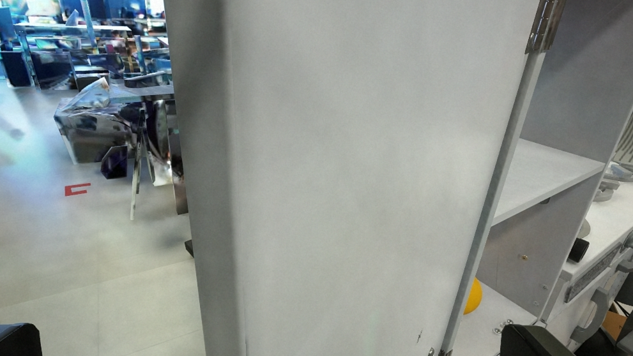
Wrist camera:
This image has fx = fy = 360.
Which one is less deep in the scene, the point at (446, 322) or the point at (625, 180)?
the point at (446, 322)

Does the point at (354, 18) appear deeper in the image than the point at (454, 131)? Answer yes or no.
no

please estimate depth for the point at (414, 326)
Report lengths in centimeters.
~17.1 cm

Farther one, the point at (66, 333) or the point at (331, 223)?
the point at (66, 333)

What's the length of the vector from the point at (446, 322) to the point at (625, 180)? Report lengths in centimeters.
~71.4 cm

